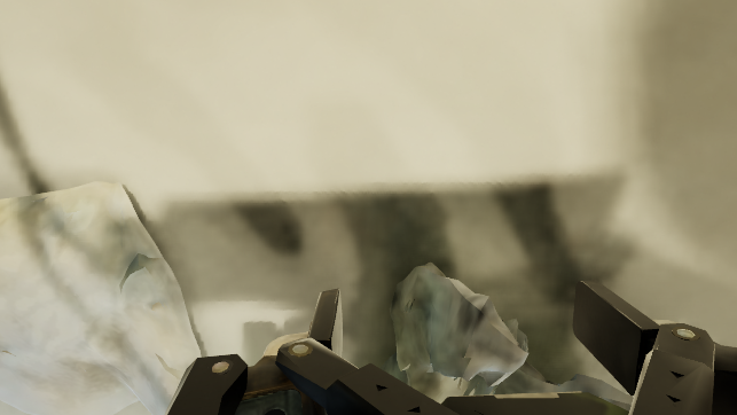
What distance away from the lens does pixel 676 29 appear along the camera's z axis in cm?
11.8

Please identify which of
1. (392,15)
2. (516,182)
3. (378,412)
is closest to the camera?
(378,412)

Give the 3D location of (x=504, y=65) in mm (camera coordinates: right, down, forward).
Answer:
(40, -42, 126)

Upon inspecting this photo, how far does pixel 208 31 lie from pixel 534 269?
5.37 inches

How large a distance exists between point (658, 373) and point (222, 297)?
0.488ft

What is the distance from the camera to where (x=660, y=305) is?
0.161 m

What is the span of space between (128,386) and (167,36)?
0.517ft

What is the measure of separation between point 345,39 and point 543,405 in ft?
0.354

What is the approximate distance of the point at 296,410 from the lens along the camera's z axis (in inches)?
4.13

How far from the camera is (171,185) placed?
154mm

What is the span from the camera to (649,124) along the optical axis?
0.131m

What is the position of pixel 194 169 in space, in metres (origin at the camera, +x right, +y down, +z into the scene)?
(-0.061, -0.013, 0.150)

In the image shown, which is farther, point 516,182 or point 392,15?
point 516,182

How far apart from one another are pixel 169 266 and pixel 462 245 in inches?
4.37

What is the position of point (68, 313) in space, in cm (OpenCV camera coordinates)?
(-11.4, 4.0, 16.5)

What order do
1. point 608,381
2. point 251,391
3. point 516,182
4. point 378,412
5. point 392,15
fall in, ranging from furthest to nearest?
point 608,381 > point 516,182 > point 392,15 > point 251,391 > point 378,412

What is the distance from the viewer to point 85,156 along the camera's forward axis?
15.1cm

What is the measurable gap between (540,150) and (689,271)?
7.5cm

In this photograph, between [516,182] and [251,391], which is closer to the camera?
[251,391]

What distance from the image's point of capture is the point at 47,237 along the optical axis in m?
0.149

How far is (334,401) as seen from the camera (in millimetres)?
89

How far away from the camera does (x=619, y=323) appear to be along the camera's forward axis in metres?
0.128
